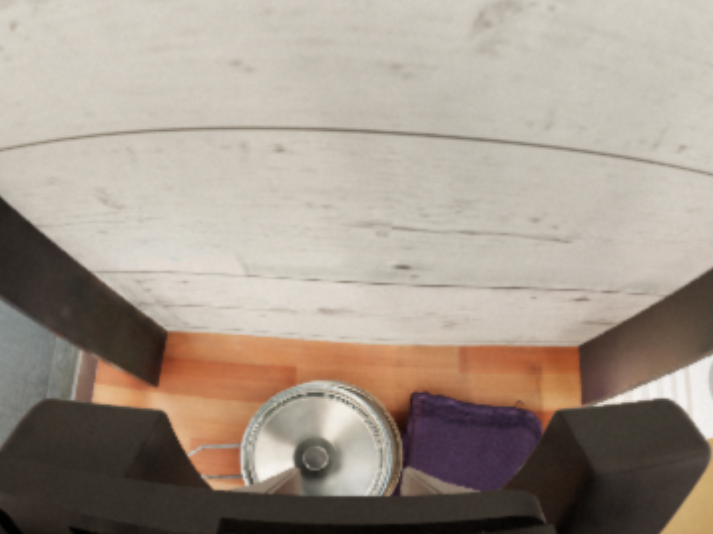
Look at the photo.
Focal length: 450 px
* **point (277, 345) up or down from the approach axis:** down
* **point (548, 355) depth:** 31 centimeters
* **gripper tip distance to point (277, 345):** 18 centimeters
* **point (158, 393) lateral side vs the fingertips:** left
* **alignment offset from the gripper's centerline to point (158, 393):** left by 14 centimeters, down by 8 centimeters
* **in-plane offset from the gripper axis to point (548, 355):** right by 15 centimeters, down by 6 centimeters
